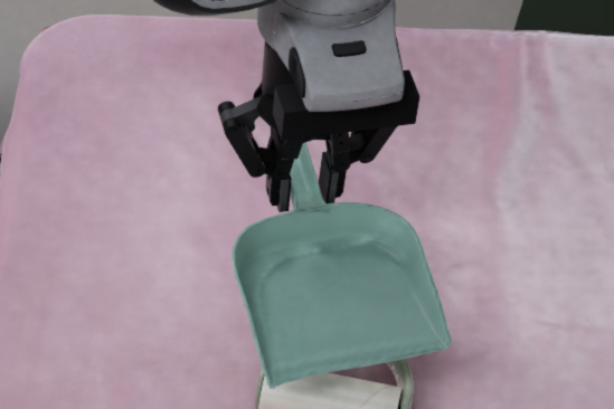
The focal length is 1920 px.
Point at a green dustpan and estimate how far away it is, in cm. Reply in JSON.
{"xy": [321, 307], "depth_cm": 136.6}
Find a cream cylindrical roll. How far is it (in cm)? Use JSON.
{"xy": [324, 408], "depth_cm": 138.2}
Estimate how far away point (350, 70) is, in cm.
120.7
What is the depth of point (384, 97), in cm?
121.2
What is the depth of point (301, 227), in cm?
139.2
